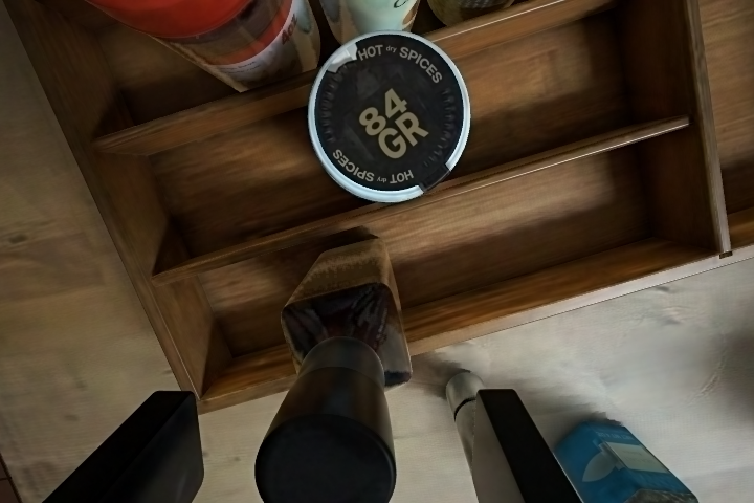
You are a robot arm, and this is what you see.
Prompt: Which direction and how far sideways to align the fingertips with the dark bottle at x=360, y=327?
Response: 3 millimetres to the right.

Prompt: Using the camera on my hand, how far up or down is point x=105, y=27 from where I point?
Options: 120 millimetres down | 120 millimetres up
Response: 120 millimetres up

Prompt: to reach point x=75, y=261 do the jaws go right?
Options: No | Yes
Response: No

